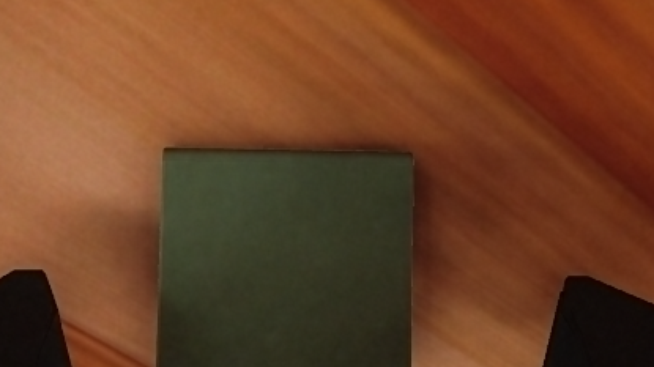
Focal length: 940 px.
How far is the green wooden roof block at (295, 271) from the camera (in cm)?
10.8
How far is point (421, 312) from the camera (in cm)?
12.7
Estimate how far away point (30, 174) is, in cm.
11.3
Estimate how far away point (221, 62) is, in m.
0.104
